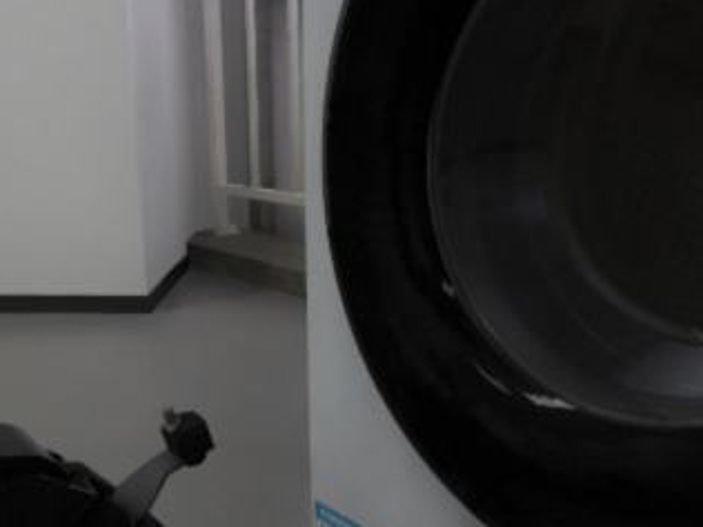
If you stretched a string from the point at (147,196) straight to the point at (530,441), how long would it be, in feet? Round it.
5
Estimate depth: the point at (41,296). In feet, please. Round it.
6
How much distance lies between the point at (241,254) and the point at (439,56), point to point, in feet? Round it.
6
